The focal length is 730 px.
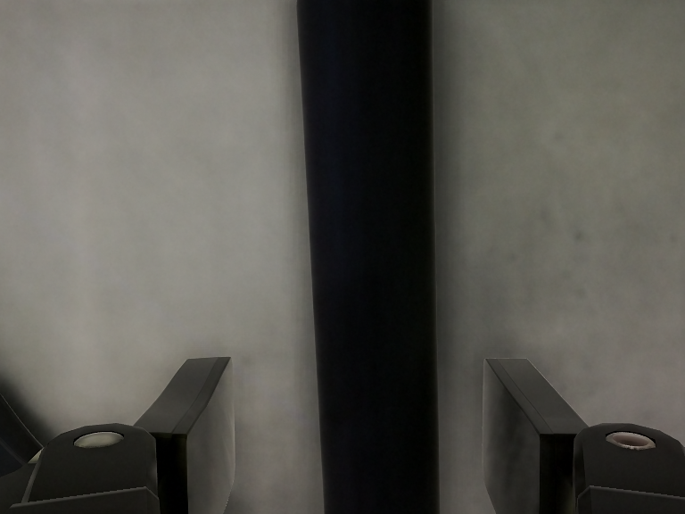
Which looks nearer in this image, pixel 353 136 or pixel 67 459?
pixel 67 459

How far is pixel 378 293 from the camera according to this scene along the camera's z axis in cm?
12.2

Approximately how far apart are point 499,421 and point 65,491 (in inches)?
2.56

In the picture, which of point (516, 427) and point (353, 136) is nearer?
point (516, 427)

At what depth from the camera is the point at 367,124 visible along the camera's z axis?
0.119 metres

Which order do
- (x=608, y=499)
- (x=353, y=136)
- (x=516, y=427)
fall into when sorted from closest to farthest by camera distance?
(x=608, y=499) < (x=516, y=427) < (x=353, y=136)

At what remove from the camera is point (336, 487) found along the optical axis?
12.9cm

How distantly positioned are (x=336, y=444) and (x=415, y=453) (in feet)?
0.045

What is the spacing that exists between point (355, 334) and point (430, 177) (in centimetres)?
3.0

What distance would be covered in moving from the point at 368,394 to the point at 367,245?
0.083 feet

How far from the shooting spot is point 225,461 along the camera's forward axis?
0.366 feet

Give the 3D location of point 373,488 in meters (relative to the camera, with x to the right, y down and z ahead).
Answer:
(0.005, 0.040, 0.125)

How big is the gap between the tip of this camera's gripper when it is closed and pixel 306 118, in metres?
0.051

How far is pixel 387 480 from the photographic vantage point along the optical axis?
125 millimetres

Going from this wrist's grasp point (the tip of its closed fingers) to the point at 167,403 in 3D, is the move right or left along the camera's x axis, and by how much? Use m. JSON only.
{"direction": "left", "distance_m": 0.026}

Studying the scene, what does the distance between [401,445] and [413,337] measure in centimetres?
1.9

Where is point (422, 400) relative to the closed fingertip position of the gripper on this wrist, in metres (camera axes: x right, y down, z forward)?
(0.011, -0.001, 0.001)

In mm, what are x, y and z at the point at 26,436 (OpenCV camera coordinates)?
(-64, 36, 147)

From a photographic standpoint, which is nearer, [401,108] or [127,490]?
[127,490]

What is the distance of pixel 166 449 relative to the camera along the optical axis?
3.37 inches

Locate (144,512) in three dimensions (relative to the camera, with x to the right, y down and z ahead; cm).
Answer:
(-1.5, 1.9, 5.3)

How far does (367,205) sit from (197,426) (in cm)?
4.7

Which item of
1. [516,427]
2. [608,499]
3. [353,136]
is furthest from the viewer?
[353,136]

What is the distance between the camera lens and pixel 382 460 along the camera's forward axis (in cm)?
12.4

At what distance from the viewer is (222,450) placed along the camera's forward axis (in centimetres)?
10.9

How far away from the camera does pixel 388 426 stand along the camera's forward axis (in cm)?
12.4

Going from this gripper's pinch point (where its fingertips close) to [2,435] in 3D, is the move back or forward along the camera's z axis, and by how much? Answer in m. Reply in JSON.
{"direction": "forward", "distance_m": 0.019}
